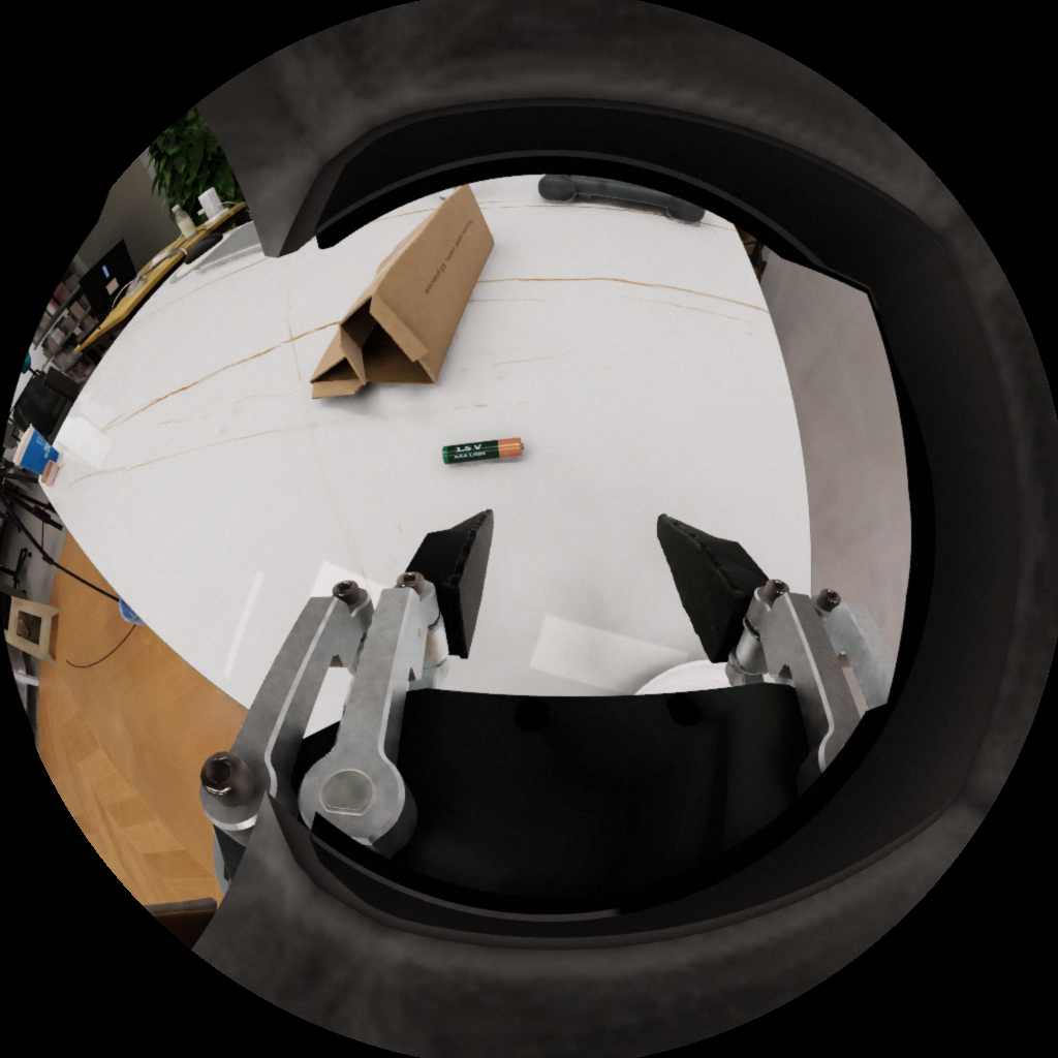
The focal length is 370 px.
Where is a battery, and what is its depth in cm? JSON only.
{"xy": [509, 448], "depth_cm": 19.5}
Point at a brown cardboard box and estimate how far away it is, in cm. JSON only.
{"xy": [443, 275], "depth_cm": 21.7}
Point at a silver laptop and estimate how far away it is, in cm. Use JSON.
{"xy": [248, 237], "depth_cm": 40.1}
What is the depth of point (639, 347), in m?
0.234
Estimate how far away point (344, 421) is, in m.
0.222
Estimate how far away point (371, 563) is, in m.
0.186
